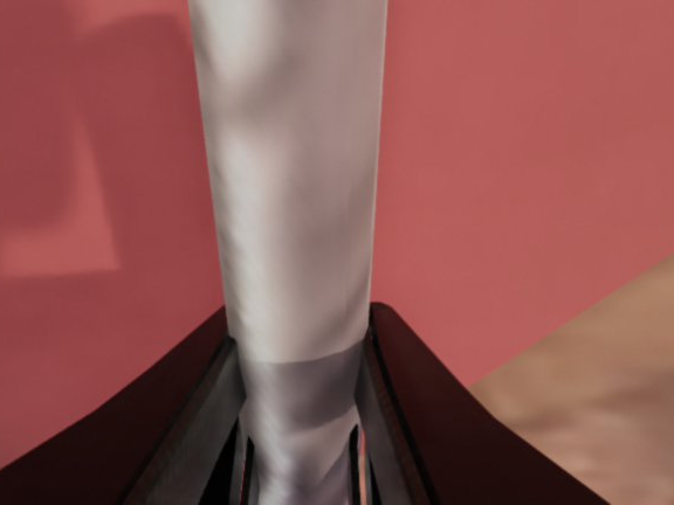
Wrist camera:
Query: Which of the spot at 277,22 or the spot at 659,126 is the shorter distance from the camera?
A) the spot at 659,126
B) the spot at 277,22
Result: B
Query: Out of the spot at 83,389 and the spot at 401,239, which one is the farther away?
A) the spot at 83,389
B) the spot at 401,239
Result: A
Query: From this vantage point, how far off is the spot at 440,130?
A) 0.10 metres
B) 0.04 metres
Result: A
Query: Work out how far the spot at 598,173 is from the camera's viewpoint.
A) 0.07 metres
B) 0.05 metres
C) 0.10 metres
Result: C
